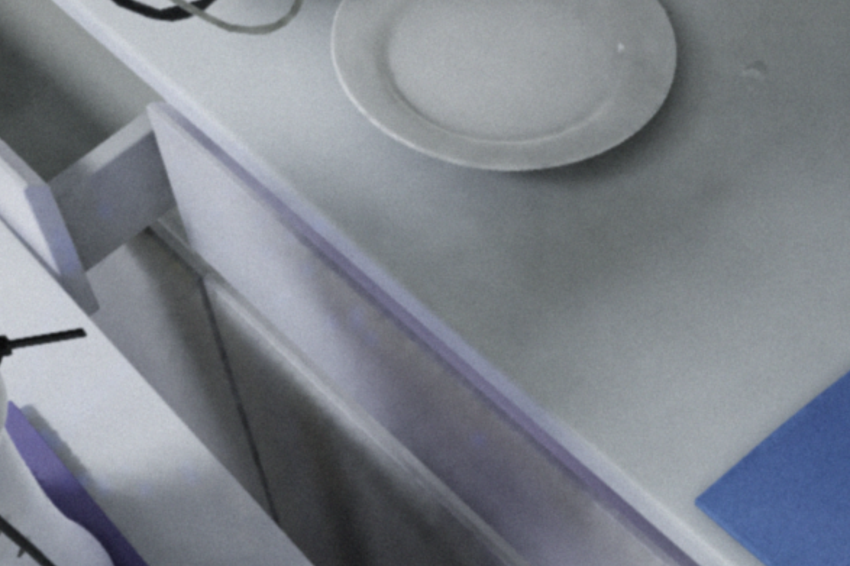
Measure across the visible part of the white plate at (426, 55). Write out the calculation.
Actual size ≈ 18.8 cm
Edge pixels: (331, 49), (676, 49)
Size in the image = 676 − 331 = 345 px
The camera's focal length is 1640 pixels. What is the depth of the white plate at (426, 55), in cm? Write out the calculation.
Depth = focal length × actual size ÷ size in the image = 1640 × 18.8 ÷ 345 = 89.4 cm
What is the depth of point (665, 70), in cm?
88.8
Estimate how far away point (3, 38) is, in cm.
129.5
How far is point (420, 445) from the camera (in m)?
1.03
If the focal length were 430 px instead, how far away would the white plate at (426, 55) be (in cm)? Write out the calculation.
Depth = focal length × actual size ÷ size in the image = 430 × 18.8 ÷ 345 = 23.4 cm
